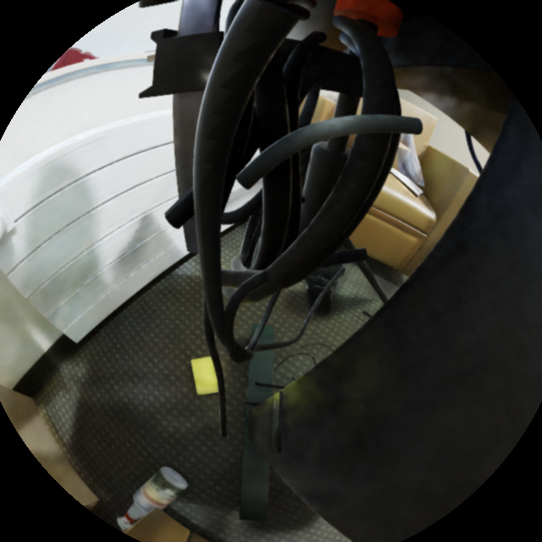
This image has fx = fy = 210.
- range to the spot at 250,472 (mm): 341
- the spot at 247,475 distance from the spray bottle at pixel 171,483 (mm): 197
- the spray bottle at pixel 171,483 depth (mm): 271
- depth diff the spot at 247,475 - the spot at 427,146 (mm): -503
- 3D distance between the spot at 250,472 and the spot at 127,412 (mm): 400
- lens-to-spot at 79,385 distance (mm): 408
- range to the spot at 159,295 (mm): 717
